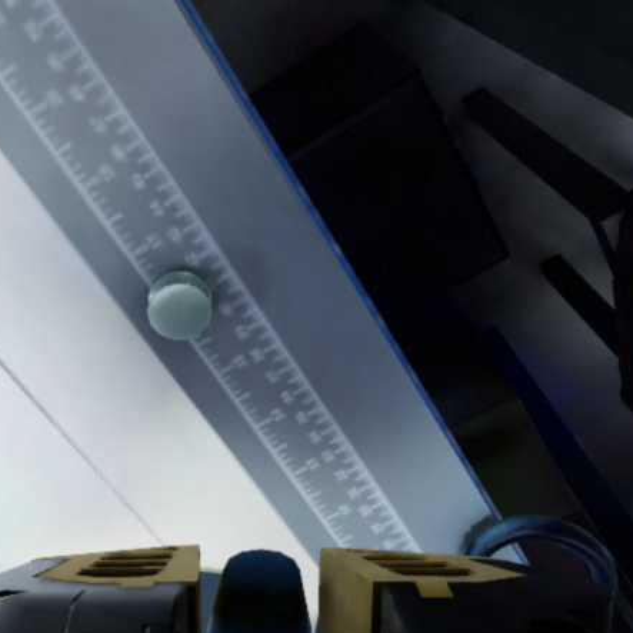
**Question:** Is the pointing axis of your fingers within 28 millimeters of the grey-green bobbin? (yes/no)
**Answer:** no

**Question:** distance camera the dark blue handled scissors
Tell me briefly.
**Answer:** 311 millimeters, roughly.

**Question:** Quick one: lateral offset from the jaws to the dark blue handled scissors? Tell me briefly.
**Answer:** 102 millimeters to the right, roughly.

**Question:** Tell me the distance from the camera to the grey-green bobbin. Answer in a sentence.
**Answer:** Its depth is about 258 millimeters.

